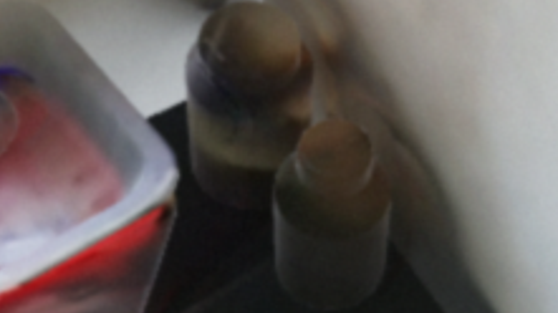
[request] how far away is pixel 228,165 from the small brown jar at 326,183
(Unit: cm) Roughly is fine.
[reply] 10 centimetres
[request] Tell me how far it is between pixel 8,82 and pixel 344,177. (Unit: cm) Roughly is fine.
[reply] 18 centimetres
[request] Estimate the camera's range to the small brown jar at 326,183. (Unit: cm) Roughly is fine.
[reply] 80 centimetres
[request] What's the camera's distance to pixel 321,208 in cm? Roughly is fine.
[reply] 82 centimetres
